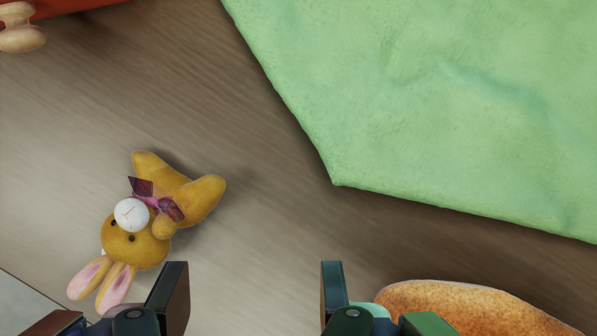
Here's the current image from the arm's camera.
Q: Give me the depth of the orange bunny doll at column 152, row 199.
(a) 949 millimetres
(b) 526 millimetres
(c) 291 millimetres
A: c
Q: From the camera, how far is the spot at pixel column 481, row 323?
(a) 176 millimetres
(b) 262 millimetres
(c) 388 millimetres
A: b
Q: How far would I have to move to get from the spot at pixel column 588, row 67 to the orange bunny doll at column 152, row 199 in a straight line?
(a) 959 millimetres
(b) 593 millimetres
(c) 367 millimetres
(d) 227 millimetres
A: d
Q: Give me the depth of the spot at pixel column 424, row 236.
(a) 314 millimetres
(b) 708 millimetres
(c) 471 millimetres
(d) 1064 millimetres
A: a
